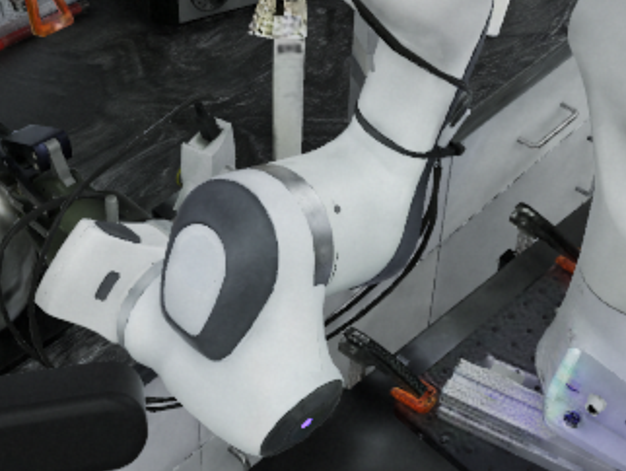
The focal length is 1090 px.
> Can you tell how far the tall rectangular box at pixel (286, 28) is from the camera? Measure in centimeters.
~101.4 centimeters
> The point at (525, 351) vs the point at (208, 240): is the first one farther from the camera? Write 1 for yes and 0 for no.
1
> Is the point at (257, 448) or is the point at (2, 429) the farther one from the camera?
the point at (257, 448)
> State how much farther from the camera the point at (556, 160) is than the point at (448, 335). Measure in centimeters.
~38.5 centimeters
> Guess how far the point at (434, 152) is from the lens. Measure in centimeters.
~70.1 centimeters
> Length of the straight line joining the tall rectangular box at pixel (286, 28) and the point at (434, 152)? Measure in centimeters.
~35.9 centimeters
